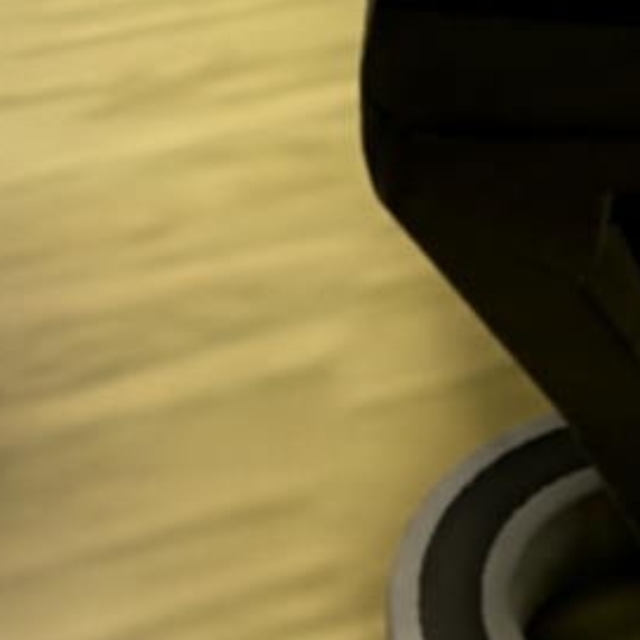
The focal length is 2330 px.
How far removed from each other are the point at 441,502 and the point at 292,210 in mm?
63

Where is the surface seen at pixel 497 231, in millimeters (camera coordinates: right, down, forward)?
(13, -6, 165)

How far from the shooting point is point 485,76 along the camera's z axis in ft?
0.505

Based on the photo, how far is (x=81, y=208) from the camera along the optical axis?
0.937ft

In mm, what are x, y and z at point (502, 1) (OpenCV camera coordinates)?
(12, -21, 151)

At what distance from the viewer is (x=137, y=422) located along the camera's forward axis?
0.850 feet

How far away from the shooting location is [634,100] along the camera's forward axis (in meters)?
0.154

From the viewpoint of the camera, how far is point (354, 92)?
299 millimetres

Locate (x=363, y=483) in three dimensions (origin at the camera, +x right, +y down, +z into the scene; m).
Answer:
(0.005, 0.018, 0.251)

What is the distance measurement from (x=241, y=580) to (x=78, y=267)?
0.174 feet

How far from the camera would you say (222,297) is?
0.273 meters

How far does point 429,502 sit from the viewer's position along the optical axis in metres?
0.232

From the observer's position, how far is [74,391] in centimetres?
26.3

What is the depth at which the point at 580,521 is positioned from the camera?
0.233 metres

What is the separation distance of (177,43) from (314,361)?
63 mm
